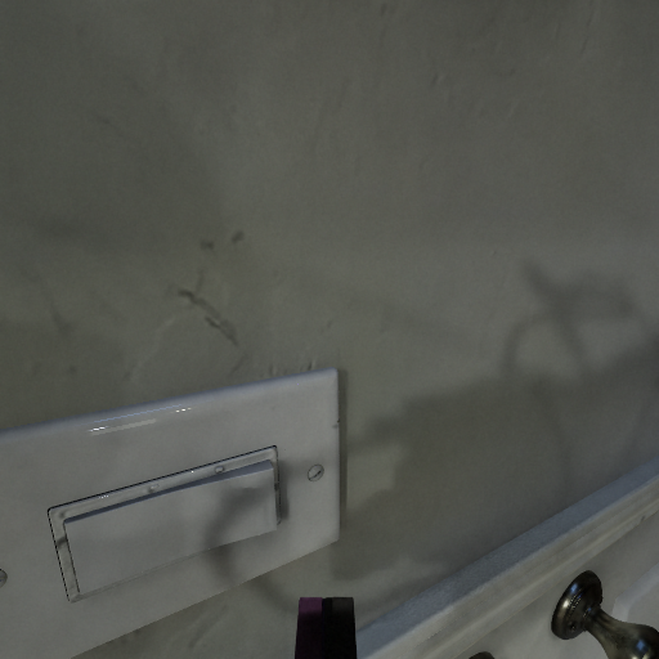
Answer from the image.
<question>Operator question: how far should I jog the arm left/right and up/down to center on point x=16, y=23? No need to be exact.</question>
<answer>7 cm left / 13 cm up</answer>
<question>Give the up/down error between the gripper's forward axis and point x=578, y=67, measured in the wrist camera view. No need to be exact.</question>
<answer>16 cm up</answer>
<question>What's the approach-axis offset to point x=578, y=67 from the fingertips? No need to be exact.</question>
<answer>approx. 14 cm</answer>
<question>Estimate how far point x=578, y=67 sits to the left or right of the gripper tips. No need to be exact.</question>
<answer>12 cm right</answer>
